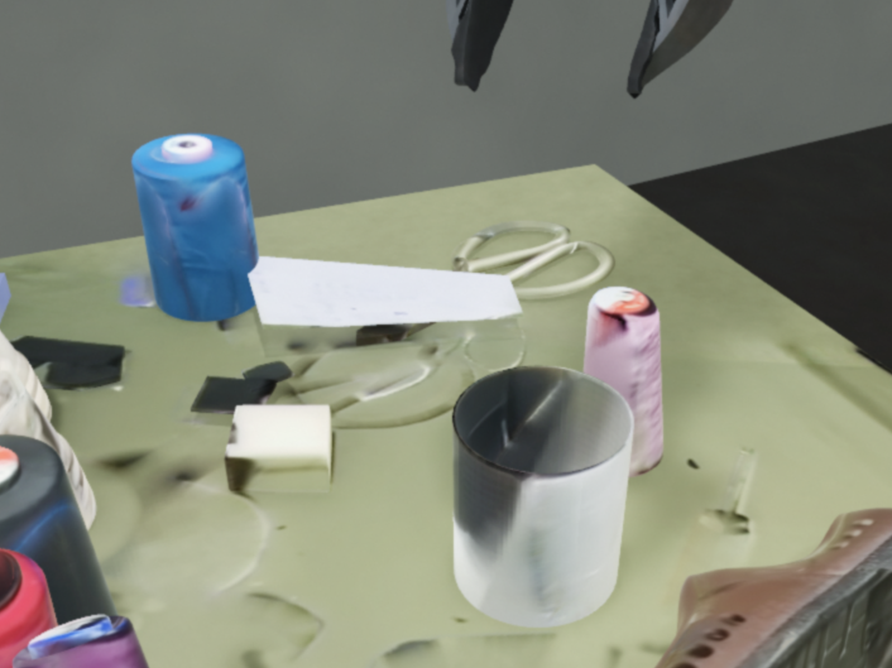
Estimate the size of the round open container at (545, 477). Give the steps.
Physical size ~ 12.8 cm
Edges: (543, 366), (543, 627)
Apparent size = 627 - 366 = 261 px
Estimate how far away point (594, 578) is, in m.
0.55
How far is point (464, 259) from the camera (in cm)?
81.4
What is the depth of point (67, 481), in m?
0.47
